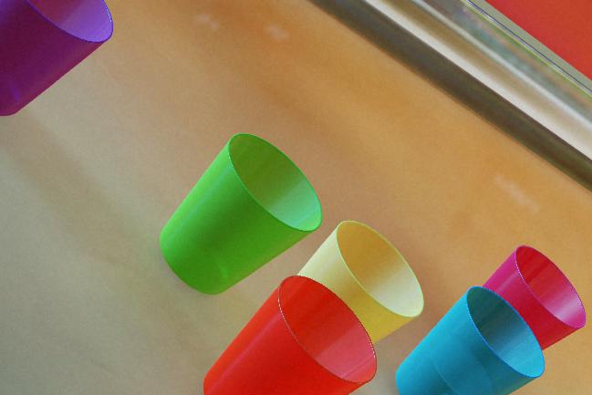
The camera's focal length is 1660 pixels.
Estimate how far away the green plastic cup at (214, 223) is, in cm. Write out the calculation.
Actual size: about 10.5 cm
Endpoints: (164, 258), (298, 167)
Apparent size = sqrt((298 - 164)^2 + (258 - 167)^2) = 162 px
Distance = focal length * actual size / apparent size = 1660 * 10.5 / 162 = 107.6 cm
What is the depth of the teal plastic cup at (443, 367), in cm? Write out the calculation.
Actual size: about 10.5 cm
Endpoints: (399, 393), (524, 321)
Apparent size = sqrt((524 - 399)^2 + (393 - 321)^2) = 144 px
Distance = focal length * actual size / apparent size = 1660 * 10.5 / 144 = 121.0 cm
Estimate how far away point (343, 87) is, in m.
1.434
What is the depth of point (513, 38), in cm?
167.7
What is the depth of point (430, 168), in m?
1.462
